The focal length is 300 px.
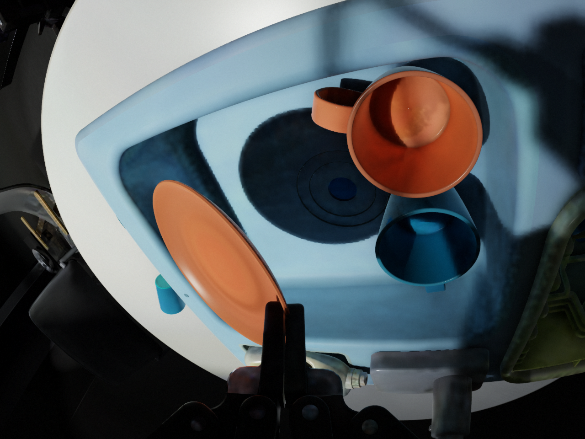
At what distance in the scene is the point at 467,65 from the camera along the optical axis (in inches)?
4.32

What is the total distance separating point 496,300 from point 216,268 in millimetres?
158

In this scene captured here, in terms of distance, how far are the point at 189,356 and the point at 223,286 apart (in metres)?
0.591

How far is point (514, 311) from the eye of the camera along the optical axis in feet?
0.433

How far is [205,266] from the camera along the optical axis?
0.160 metres

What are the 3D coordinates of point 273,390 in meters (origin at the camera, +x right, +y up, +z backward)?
(-0.006, -0.055, -0.087)

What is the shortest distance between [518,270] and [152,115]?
18.1 centimetres

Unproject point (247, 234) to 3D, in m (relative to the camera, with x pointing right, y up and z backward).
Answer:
(-0.036, -0.012, -0.240)

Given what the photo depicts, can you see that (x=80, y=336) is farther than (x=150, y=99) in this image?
Yes

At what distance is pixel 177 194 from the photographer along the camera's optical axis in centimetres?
12.9

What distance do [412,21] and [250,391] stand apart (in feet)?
0.410

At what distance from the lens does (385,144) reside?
0.153m

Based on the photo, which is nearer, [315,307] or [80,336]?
[315,307]

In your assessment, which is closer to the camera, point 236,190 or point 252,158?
point 252,158

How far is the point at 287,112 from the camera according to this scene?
0.165 metres

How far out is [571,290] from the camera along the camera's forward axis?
177mm

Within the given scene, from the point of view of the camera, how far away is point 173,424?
7.3 centimetres

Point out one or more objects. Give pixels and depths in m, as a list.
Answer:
- yellow green basket [548,318]: 0.170 m
- blue mug [447,236]: 0.176 m
- grey toy faucet [447,382]: 0.161 m
- orange saucer [213,264]: 0.149 m
- orange mug [405,109]: 0.143 m
